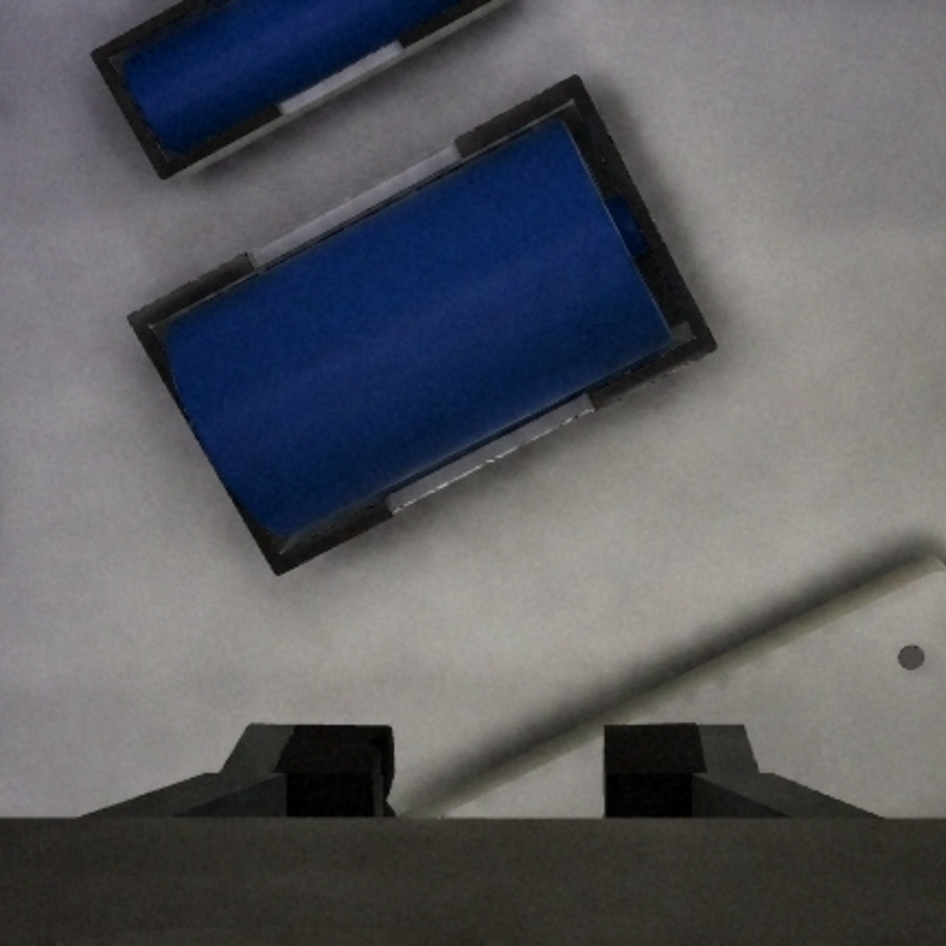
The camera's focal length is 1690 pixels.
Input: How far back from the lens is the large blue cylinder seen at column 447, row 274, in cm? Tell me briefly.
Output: Approximately 21 cm.
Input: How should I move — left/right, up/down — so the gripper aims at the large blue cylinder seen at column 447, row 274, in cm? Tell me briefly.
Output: Slide 1 cm left and 5 cm up.
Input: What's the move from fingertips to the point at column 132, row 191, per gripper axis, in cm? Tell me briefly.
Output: 5 cm left, 6 cm up and 7 cm forward to get there.
